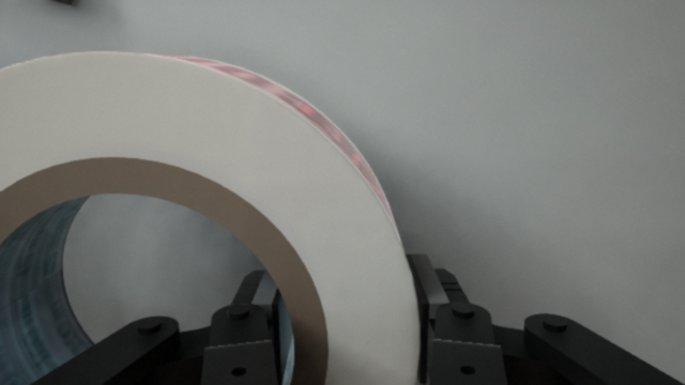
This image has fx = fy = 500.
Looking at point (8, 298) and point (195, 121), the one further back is point (8, 298).
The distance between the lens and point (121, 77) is 107 mm.
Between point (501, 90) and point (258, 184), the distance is 105 mm.
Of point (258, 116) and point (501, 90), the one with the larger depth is point (501, 90).
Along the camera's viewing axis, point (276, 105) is 109 mm out.
